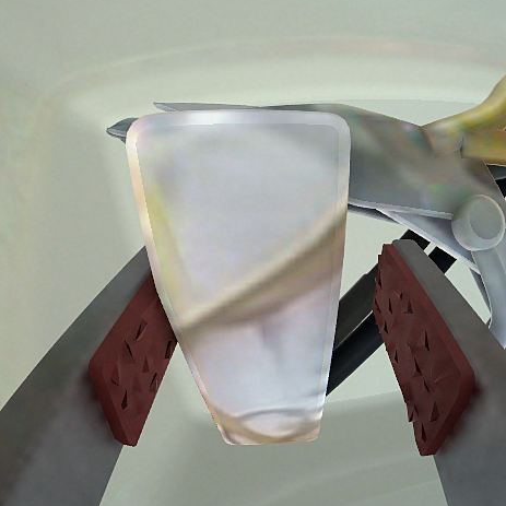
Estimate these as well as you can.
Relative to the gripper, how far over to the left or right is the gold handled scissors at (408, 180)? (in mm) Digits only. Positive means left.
-32
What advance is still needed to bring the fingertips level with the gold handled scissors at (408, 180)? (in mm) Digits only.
20
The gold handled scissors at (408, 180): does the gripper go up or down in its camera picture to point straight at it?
up
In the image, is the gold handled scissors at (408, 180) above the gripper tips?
yes
